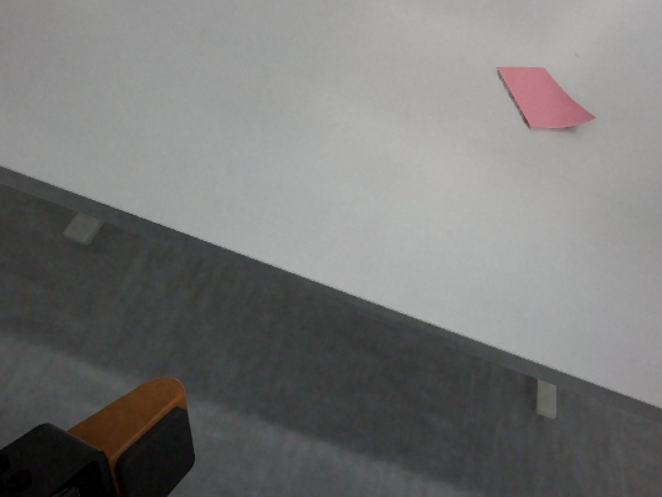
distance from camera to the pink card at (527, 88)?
Roughly 28.4 cm.
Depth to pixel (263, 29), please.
Roughly 24.1 cm.
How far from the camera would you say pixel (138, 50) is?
Roughly 20.6 cm.
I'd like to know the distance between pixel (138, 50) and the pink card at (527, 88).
Roughly 28.5 cm.
